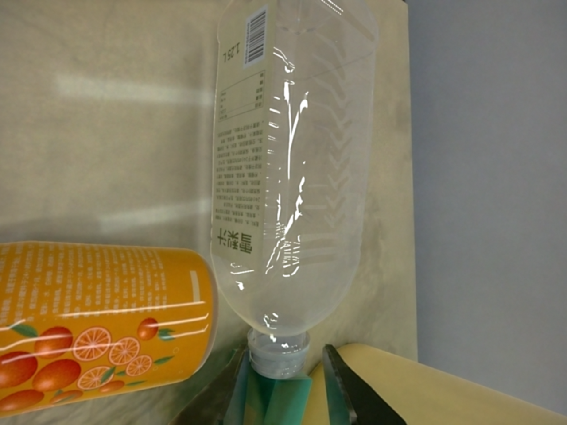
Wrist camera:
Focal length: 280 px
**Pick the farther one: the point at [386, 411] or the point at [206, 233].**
The point at [206, 233].

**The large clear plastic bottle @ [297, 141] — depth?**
About 5.2 inches.

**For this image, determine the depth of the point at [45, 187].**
About 5.1 inches.

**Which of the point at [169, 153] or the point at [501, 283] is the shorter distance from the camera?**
The point at [169, 153].

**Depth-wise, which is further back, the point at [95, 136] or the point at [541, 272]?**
The point at [541, 272].

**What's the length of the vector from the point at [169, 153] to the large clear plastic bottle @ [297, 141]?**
About 3.3 inches.

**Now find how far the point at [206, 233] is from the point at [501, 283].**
About 16.9 inches.

